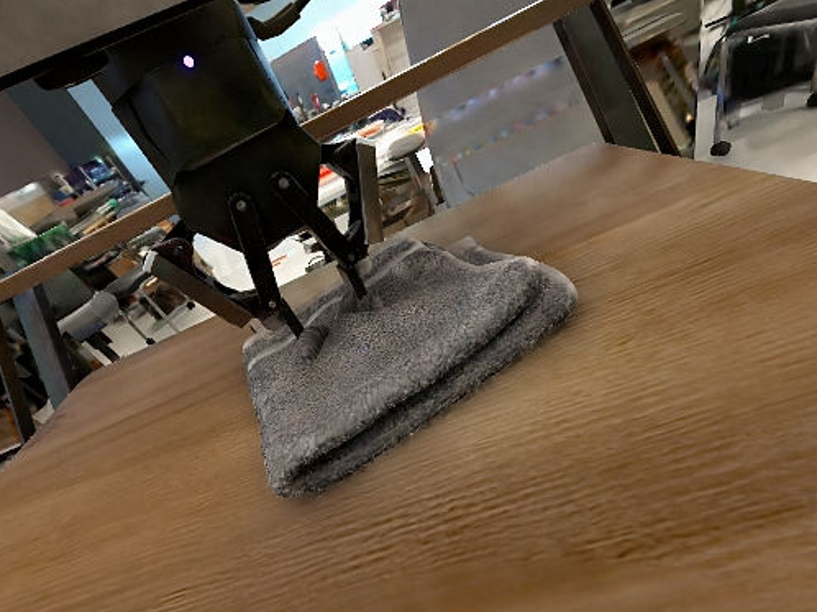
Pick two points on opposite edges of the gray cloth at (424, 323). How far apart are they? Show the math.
True size ≈ 16.5 cm
Endpoints: (259, 423), (531, 259)
Apparent size = √((531 - 259)² + (423 - 259)²) = 318 px
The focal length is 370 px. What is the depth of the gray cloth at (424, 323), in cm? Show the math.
Distance = focal length · true size / apparent size = 370 · 16.5 / 318 = 19.2 cm
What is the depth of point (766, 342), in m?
0.144
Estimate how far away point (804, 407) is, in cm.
12.2
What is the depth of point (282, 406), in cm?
20.2
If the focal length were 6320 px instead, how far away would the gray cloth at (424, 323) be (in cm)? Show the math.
Distance = focal length · true size / apparent size = 6320 · 16.5 / 318 = 327.9 cm
